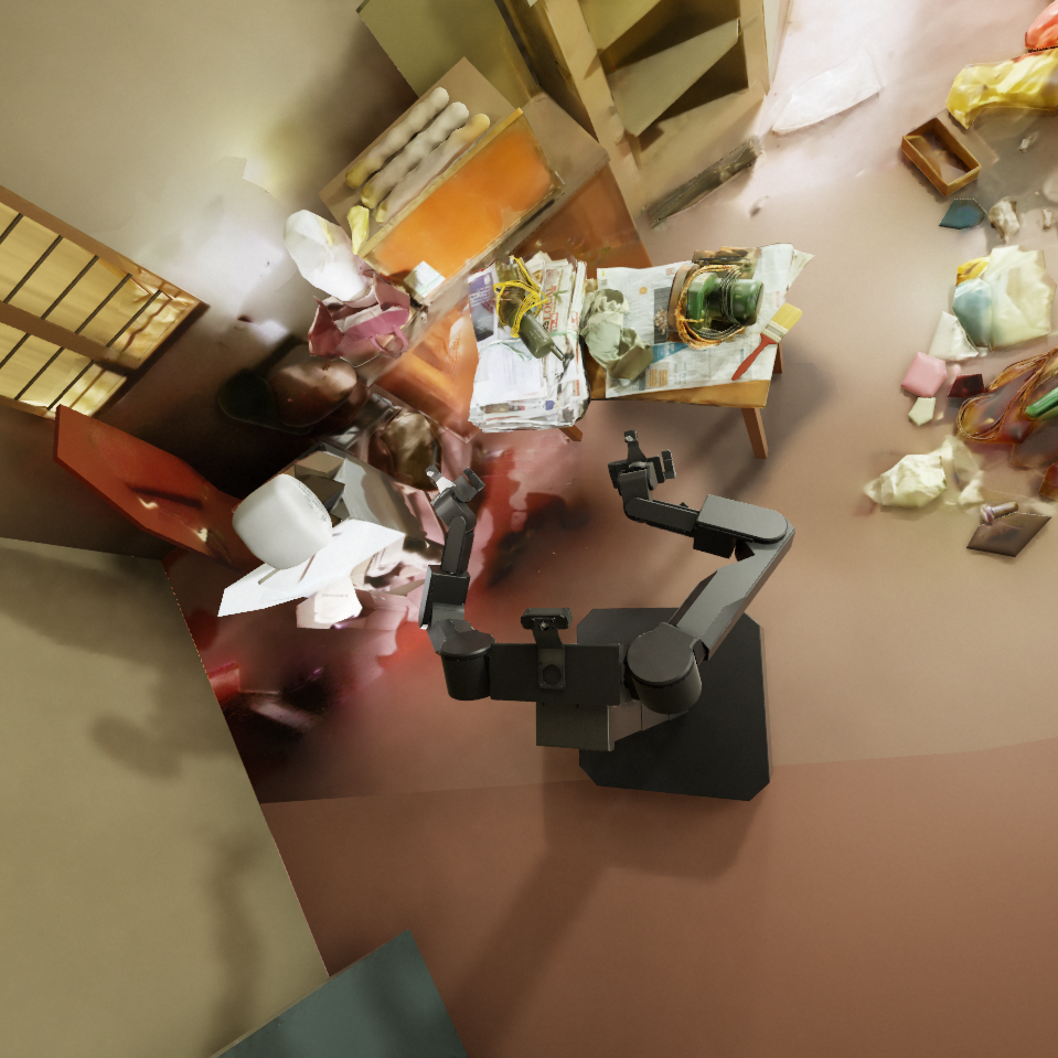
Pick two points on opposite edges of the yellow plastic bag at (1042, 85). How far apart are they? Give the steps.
Actual span ≈ 19.9 cm
Edge pixels: (1031, 53), (1052, 110)
Span in the image = √((1052 - 1031)² + (110 - 53)²) = 61 px
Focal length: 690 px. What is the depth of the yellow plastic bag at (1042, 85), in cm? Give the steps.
Distance from the camera = focal length × actual span / span in the image = 690 × 19.9 / 61 = 225.1 cm
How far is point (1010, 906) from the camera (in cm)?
202.7
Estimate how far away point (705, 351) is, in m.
1.940
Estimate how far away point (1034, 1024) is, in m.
1.963
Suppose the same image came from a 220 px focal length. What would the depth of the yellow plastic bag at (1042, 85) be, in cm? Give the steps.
Distance from the camera = focal length × actual span / span in the image = 220 × 19.9 / 61 = 71.8 cm
